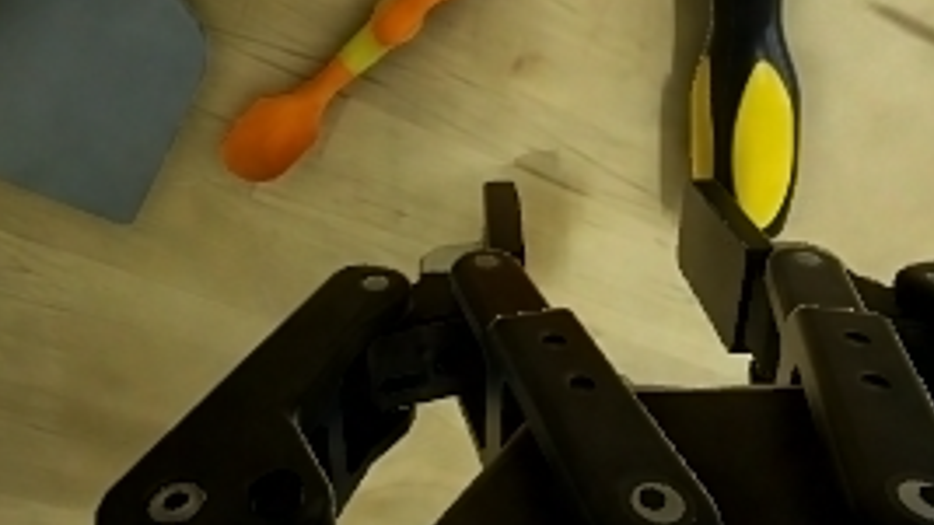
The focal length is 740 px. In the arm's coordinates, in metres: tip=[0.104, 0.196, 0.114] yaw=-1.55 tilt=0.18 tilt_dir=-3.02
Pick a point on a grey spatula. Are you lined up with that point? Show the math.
Grey spatula: at (71, 33)
Where the gripper would land: (559, 102)
Gap right in the picture: about -0.133 m
Gap up in the picture: about 0.027 m
Picture right, in the arm's axes = (cos(yaw), sin(yaw)) = (cos(-1.55), sin(-1.55)) = (0.021, -1.000)
Picture up, in the arm's axes = (-sin(yaw), cos(yaw)) = (1.000, 0.021)
Move = gap right * picture right + gap up * picture up = -0.133 * (0.021, -1.000) + 0.027 * (1.000, 0.021) = (0.024, 0.134) m
Target = tip + move = (0.104, 0.196) + (0.024, 0.134) = (0.128, 0.330) m
Length of the move = sqrt(0.024^2 + 0.134^2) = 0.136 m
Lined up (within 0.02 m)? 0.136 >= 0.02, so no
